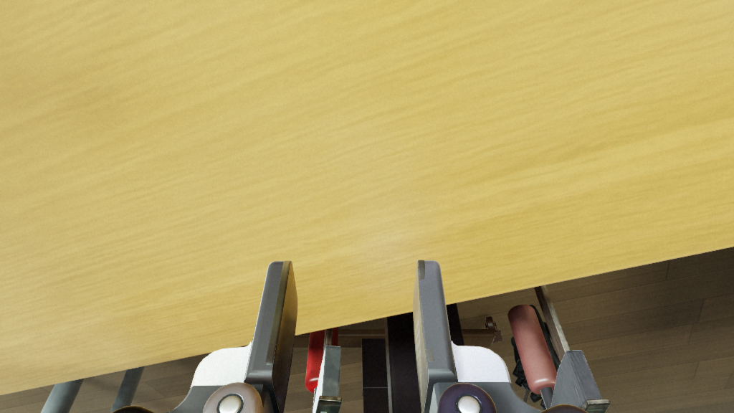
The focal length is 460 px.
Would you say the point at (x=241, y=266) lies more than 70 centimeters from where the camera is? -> no
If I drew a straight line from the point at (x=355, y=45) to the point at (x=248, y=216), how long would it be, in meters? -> about 0.119 meters
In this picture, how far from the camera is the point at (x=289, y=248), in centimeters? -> about 28.3 centimeters
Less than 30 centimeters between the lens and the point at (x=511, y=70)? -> yes
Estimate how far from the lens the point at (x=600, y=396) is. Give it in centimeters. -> about 32.9 centimeters
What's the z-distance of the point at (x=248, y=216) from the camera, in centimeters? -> about 26.5 centimeters
